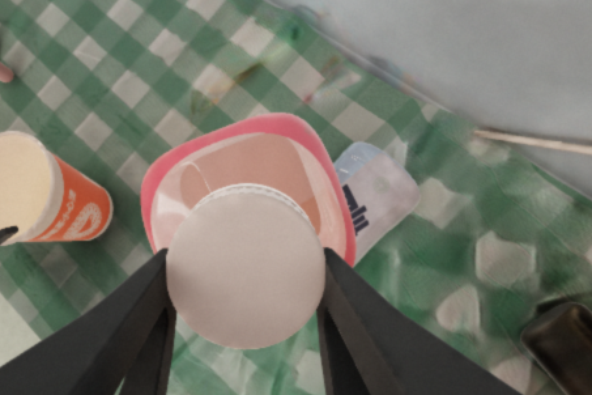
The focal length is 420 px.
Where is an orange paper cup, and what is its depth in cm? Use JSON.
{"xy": [12, 165], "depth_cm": 37.0}
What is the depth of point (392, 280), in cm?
35.0
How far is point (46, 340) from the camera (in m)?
0.061
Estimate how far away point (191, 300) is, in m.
0.094
